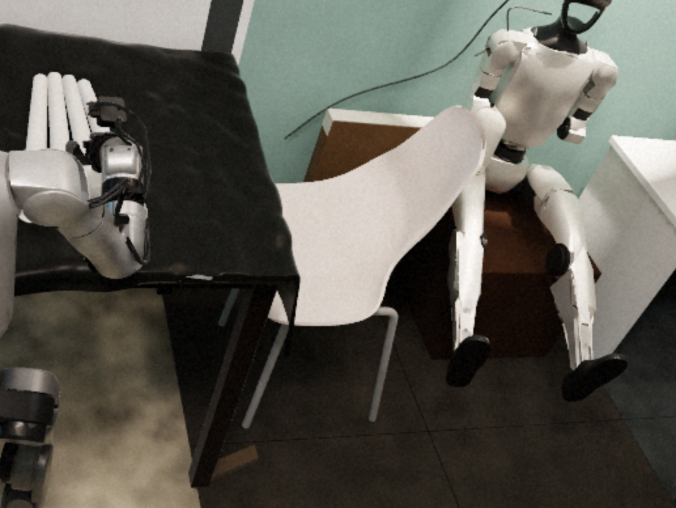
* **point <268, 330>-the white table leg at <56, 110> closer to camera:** The white table leg at <56, 110>.
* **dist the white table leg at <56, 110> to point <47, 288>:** 42 centimetres.
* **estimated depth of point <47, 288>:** 140 centimetres.
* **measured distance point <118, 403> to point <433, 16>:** 125 centimetres.
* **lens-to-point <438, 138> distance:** 210 centimetres.
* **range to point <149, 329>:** 235 centimetres.
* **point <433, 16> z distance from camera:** 223 centimetres.
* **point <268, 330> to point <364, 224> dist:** 47 centimetres.
